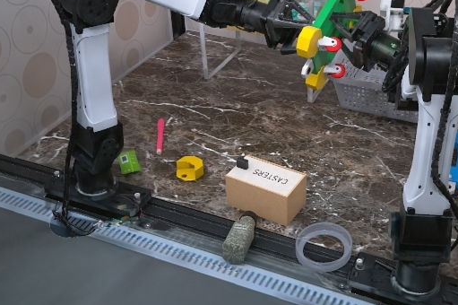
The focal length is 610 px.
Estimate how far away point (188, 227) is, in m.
1.10
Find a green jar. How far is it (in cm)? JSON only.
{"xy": [240, 232], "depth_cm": 102.5}
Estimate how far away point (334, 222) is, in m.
1.11
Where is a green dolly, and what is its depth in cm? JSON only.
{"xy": [346, 0], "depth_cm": 115.4}
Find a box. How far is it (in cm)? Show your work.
Pixel: (269, 201)
Endpoints: (225, 176), (305, 203)
Span in pixels = √((305 − 225)² + (203 − 176)²) = 84 px
Actual span ≈ 16.1 cm
Depth = focal length × actual span ÷ span in pixels = 610 × 16.1 ÷ 84 = 116.9 cm
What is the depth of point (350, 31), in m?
1.10
